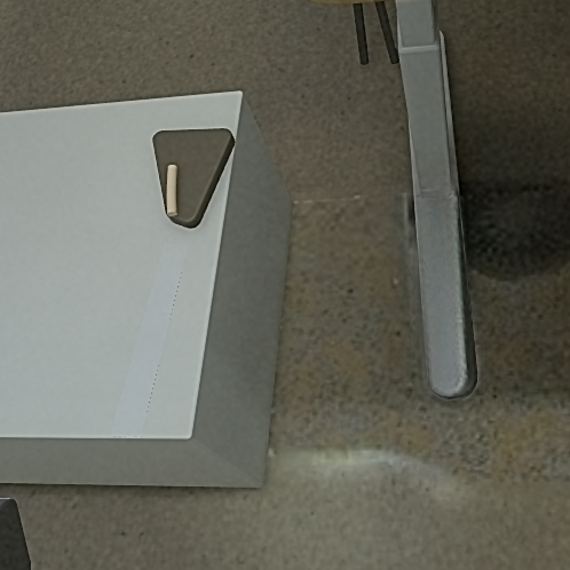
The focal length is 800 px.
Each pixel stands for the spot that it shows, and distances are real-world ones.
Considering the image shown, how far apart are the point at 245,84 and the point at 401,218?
408mm

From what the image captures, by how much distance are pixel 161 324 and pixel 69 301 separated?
0.125 meters

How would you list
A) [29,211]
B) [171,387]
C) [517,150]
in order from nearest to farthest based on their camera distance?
1. [171,387]
2. [29,211]
3. [517,150]

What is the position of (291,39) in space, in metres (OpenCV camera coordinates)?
(0.013, -0.458, 1.474)

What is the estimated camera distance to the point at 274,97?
4.687ft

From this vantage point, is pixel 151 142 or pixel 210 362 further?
pixel 151 142

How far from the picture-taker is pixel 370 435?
114.9 centimetres

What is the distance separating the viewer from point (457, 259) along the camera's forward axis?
1187 millimetres

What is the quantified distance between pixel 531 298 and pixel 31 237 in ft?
2.308

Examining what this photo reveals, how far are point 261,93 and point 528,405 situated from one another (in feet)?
2.372

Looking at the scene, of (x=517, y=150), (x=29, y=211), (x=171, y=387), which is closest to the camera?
(x=171, y=387)

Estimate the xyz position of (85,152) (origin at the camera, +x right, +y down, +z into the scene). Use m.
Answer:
(-0.260, -0.175, 1.069)

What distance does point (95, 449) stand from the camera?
0.963 meters

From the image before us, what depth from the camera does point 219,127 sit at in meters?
1.037

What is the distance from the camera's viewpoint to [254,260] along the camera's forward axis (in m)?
1.109

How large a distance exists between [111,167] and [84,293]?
176 mm

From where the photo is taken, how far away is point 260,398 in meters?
1.138

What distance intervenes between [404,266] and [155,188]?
1.390 feet

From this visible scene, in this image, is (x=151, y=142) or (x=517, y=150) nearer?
(x=151, y=142)

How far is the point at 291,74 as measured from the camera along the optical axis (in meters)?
1.441

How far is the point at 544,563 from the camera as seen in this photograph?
1.030 meters

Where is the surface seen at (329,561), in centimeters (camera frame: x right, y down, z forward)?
(6.1, 37.1, 109.6)
